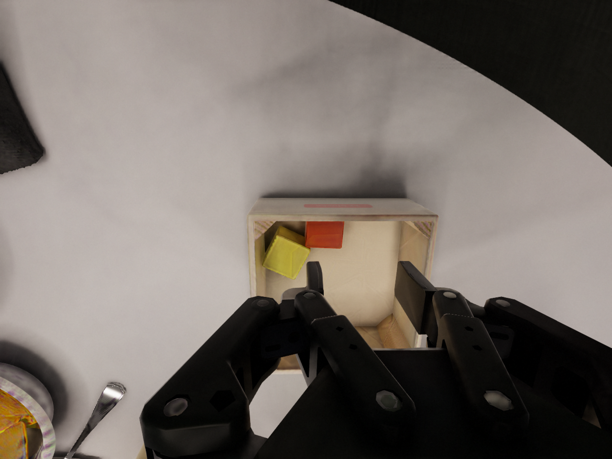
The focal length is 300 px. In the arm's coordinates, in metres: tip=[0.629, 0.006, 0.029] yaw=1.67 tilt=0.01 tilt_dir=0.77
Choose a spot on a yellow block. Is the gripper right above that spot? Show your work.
Yellow block: pixel (279, 256)
Going straight down, the gripper lands at: (339, 236)
Offset right in the picture ≈ -0.047 m
Offset up in the picture ≈ -0.017 m
Picture right, in the arm's axes = (cos(yaw), sin(yaw)) = (cos(1.67), sin(1.67)) = (-0.099, 0.995)
Picture up, in the arm's axes = (-sin(yaw), cos(yaw)) = (-0.995, -0.099)
Move = offset right × picture right + offset up × picture up = -0.047 × (-0.099, 0.995) + (-0.017) × (-0.995, -0.099) = (0.022, -0.045) m
New position = tip + move = (0.629, 0.006) + (0.022, -0.045) = (0.651, -0.039) m
Distance to move = √(0.022² + (-0.045)²) = 0.050 m
Lined up (within 0.02 m)? 0.050 ≥ 0.02, so no
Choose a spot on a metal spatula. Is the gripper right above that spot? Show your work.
Metal spatula: pixel (117, 393)
Going straight down, the gripper lands at: (339, 236)
Offset right in the picture ≈ -0.218 m
Offset up in the picture ≈ -0.182 m
Picture right, in the arm's axes = (cos(yaw), sin(yaw)) = (cos(1.67), sin(1.67)) = (-0.099, 0.995)
Picture up, in the arm's axes = (-sin(yaw), cos(yaw)) = (-0.995, -0.099)
Move = offset right × picture right + offset up × picture up = -0.218 × (-0.099, 0.995) + (-0.182) × (-0.995, -0.099) = (0.203, -0.199) m
New position = tip + move = (0.629, 0.006) + (0.203, -0.199) = (0.832, -0.193) m
Distance to move = √(0.203² + (-0.199)²) = 0.284 m
Lined up (within 0.02 m)? 0.284 ≥ 0.02, so no
